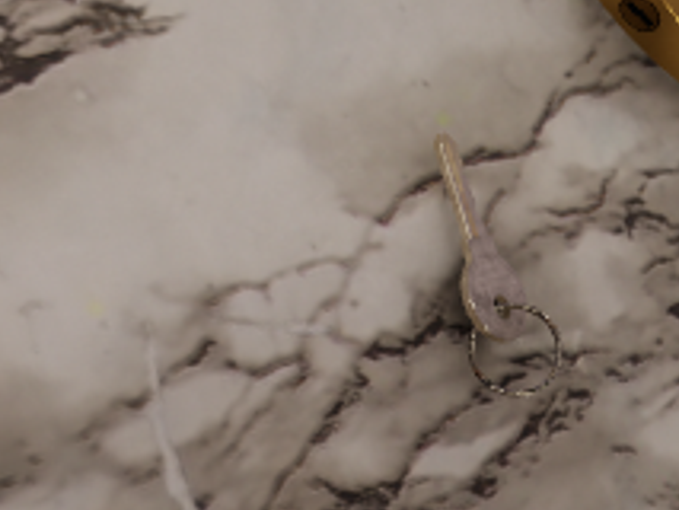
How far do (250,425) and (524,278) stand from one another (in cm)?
5.8

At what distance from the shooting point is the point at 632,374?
0.273 m

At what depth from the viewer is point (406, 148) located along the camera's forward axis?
0.260m

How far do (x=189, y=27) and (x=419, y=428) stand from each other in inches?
2.89

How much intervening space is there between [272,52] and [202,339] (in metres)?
0.049

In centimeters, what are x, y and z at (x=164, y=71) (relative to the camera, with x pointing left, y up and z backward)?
(2.7, 2.8, -24.1)

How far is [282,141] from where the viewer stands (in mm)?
248

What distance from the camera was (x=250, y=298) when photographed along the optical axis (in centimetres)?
24.0

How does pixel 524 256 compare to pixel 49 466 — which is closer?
pixel 49 466

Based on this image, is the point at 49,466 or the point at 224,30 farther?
the point at 224,30

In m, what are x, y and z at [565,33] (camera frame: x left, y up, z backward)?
(-0.041, 0.040, -0.282)

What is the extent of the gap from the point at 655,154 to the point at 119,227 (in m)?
0.107

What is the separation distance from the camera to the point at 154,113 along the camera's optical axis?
0.239 metres

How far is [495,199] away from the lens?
0.266 metres

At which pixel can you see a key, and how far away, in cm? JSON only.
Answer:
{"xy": [498, 282], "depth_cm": 25.8}

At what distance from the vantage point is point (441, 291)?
257 mm

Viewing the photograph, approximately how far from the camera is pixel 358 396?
0.805 ft
